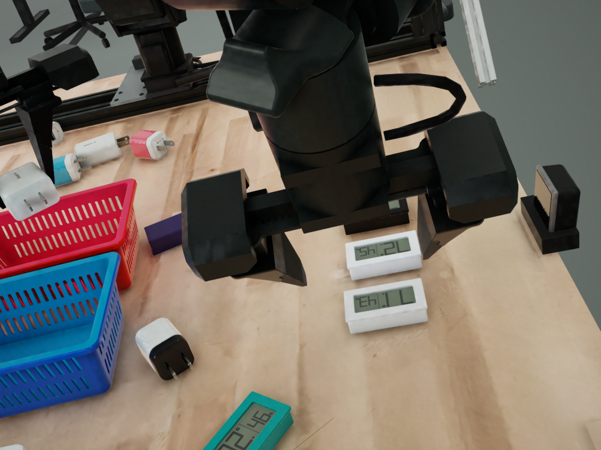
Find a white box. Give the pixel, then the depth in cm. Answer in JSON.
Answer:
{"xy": [409, 293], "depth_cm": 48.8}

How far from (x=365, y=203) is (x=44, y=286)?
311 mm

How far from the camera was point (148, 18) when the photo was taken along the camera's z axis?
860mm

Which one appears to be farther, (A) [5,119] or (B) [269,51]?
(A) [5,119]

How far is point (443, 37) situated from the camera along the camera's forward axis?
0.892m

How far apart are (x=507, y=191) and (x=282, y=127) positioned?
0.130 meters

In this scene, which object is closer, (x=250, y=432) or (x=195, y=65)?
(x=250, y=432)

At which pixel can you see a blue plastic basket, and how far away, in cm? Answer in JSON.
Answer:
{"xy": [44, 382], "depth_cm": 47.8}

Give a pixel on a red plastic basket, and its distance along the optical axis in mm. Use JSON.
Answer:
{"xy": [105, 244], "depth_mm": 558}

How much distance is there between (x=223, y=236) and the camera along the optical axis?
0.375m

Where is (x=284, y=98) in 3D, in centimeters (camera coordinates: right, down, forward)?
(-0.6, -5.0, 27.1)

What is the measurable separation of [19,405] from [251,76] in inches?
13.51

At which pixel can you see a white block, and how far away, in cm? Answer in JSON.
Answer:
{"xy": [22, 199], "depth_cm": 56.1}

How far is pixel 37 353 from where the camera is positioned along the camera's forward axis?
552 millimetres

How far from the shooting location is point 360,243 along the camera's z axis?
0.548 metres

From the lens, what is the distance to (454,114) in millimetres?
341

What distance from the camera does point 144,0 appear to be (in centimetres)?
82.8

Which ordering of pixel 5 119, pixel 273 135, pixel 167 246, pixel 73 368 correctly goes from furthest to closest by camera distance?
pixel 5 119 → pixel 167 246 → pixel 73 368 → pixel 273 135

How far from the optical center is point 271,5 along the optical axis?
0.253 m

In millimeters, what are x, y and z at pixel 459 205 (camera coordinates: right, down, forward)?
(85, -10, 363)

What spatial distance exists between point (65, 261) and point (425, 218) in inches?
12.07
